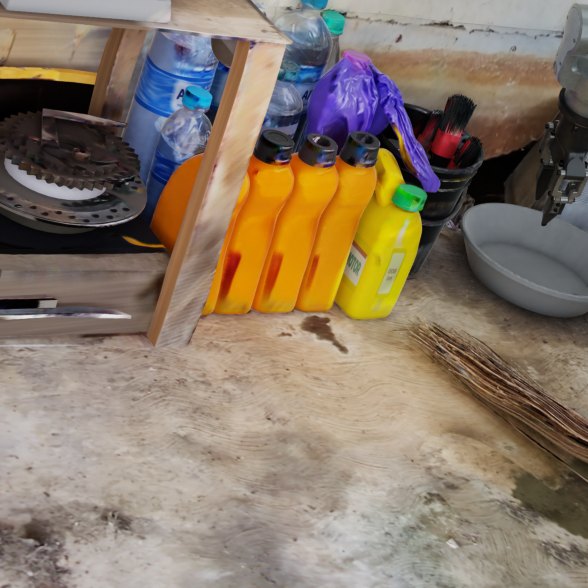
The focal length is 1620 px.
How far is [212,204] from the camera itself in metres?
1.710

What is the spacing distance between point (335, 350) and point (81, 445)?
1.362 ft

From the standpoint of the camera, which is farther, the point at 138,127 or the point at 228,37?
the point at 138,127

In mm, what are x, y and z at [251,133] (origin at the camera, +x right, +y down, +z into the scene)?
(-44, -166, 1677)

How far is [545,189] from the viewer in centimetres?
205.2

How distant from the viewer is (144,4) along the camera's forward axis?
1.535 m

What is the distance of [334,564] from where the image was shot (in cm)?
157.3

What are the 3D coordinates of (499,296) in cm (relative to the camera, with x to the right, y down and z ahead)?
(27.5, 0.3, 217.5)

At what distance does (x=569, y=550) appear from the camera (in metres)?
1.719

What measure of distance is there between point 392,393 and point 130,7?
0.586 metres

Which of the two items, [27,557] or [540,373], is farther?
[540,373]

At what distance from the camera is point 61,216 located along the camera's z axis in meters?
1.741

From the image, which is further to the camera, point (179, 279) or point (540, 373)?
point (540, 373)

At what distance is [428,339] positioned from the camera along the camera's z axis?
196.5 centimetres

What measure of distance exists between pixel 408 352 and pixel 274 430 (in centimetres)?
29.2

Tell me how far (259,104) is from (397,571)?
0.491 metres

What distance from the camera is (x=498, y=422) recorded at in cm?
189.5

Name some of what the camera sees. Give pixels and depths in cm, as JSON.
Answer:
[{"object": "straw broom", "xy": [494, 380], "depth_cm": 192.5}]
